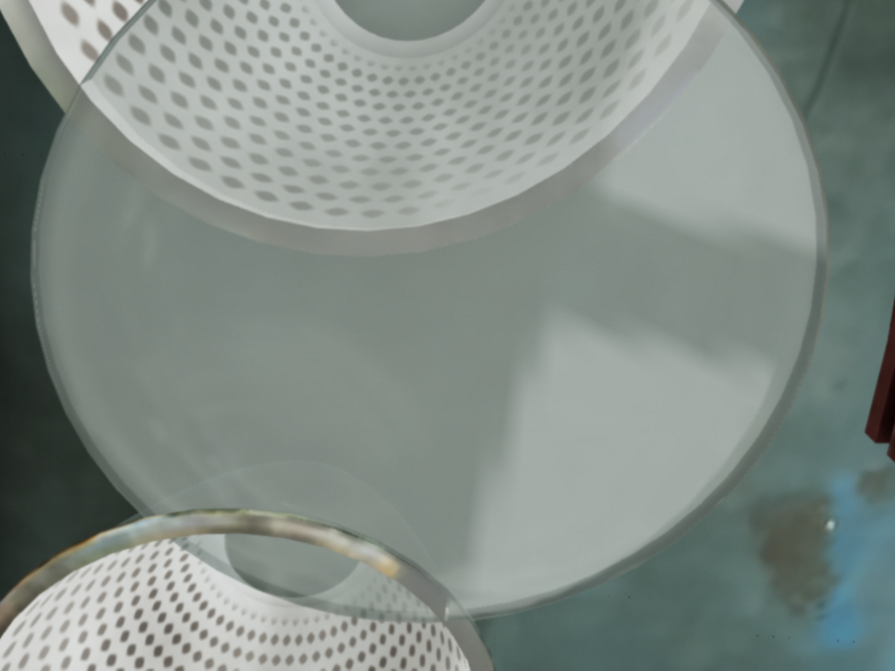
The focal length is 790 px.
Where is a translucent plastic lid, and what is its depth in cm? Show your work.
Position in the image: (562, 221)
Endpoints: (65, 113), (808, 368)
Span in pixels = √((808 - 65)² + (368 - 113)²) = 786 px
Real span ≈ 8.4 cm
Depth = focal length × real span / span in pixels = 790 × 8.4 / 786 = 8.4 cm
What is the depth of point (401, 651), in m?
0.141
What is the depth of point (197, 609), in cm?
15.0
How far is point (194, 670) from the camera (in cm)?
14.5
